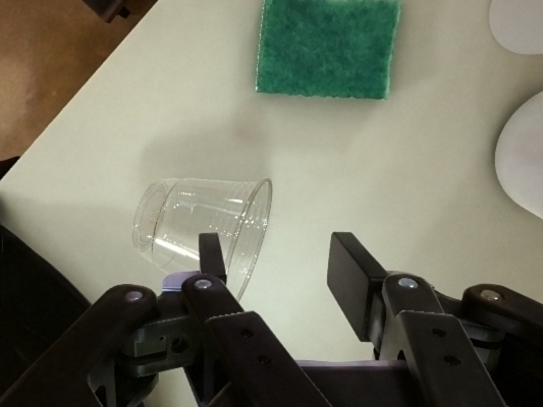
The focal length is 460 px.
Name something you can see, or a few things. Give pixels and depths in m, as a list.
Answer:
- green sponge (332, 34): 0.300 m

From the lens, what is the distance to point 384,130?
13.31 inches

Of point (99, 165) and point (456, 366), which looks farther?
point (99, 165)

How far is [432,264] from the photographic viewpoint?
367 mm

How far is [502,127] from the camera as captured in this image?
0.340 m

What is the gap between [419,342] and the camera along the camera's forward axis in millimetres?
100

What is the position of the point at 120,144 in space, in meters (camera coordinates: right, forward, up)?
(-0.113, 0.333, 0.044)

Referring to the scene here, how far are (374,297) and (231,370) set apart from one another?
2.51 inches

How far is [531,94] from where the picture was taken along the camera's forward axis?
1.099 ft

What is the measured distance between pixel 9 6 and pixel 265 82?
0.990m

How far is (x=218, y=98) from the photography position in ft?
1.073

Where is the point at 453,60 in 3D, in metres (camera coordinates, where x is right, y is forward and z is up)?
(0.112, 0.327, 0.092)

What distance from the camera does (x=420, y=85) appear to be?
1.085 feet

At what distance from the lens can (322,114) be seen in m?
0.333

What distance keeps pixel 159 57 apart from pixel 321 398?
286 mm

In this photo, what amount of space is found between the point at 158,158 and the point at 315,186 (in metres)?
0.117

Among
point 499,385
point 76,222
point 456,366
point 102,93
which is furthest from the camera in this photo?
point 76,222

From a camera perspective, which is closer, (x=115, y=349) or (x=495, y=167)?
(x=115, y=349)
